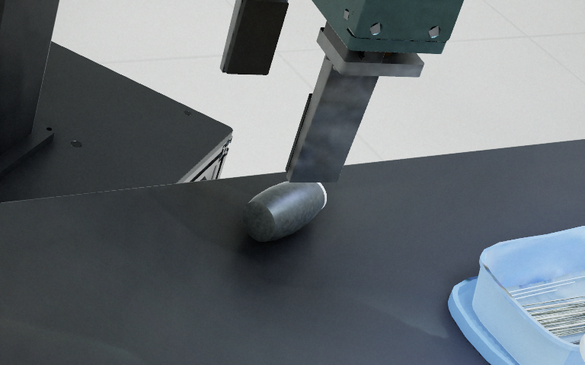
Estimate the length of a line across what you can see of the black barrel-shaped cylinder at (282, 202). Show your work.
True size ~ 2.6 cm
Endpoints: (275, 185), (294, 232)
Size in the image = sqrt((294 - 275)**2 + (232 - 185)**2) = 51 px
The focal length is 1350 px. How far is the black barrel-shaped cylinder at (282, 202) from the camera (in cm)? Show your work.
Depth = focal length * true size / size in the image = 1350 * 2.6 / 51 = 68.8 cm
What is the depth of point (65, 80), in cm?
164.5
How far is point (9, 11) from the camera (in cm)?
132.3
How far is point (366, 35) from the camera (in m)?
0.522
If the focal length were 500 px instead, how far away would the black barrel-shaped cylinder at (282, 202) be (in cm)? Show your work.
Depth = focal length * true size / size in the image = 500 * 2.6 / 51 = 25.5 cm
